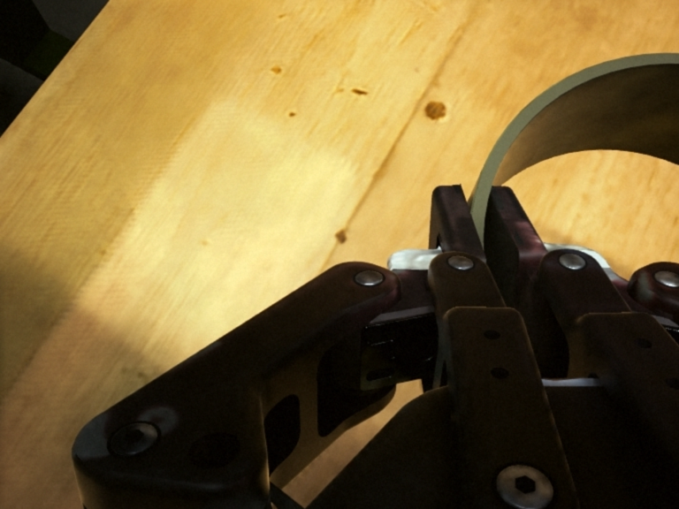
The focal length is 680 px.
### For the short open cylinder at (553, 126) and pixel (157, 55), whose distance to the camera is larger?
My answer is pixel (157, 55).

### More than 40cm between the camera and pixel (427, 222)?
No

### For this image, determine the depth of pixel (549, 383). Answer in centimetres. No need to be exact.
About 10cm from the camera.

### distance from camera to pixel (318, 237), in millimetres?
Roughly 270mm.

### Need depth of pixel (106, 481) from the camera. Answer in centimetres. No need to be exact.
Estimated at 8cm.

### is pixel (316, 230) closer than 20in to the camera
Yes

